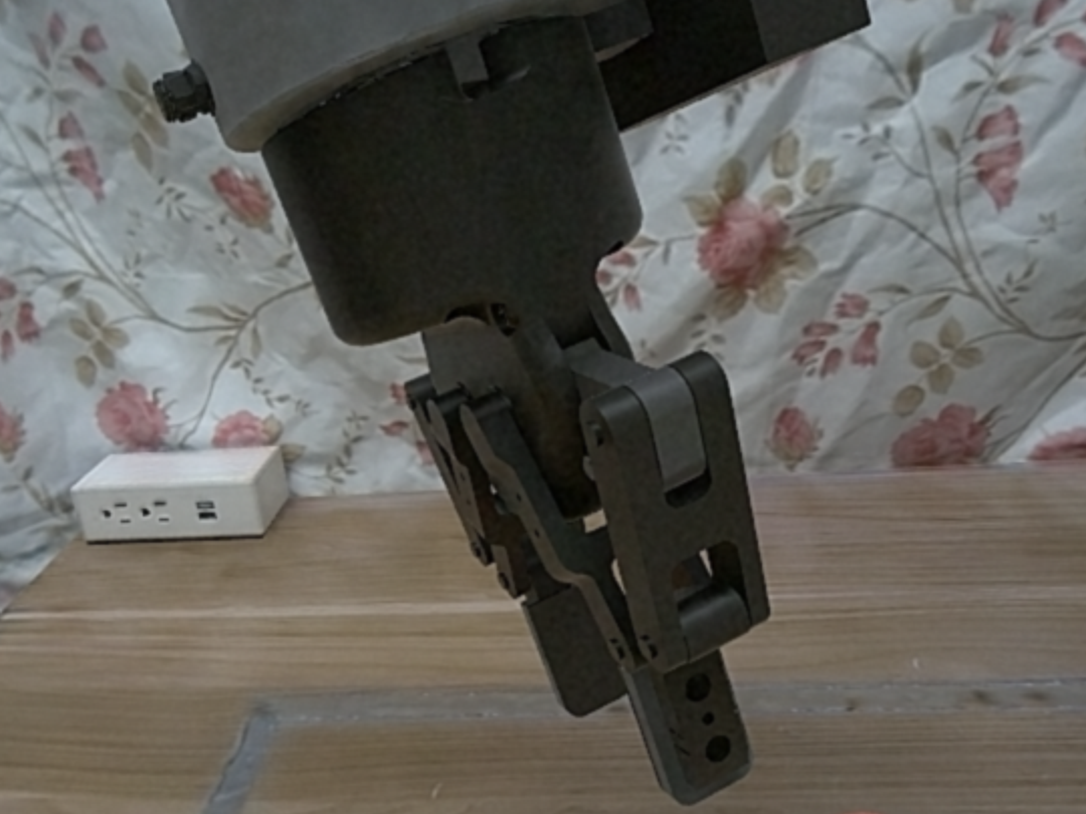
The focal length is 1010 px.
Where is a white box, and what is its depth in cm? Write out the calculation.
Position in the image: (238, 503)
Endpoints: (72, 502), (287, 491)
Size in pixels = √((287 - 72)² + (502 - 491)²) = 215 px
Physical size ≈ 15.5 cm
Distance = focal length · physical size / size in pixels = 1010 · 15.5 / 215 = 72.8 cm
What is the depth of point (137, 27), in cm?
59.8
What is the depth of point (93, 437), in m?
0.787
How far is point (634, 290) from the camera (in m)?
0.651
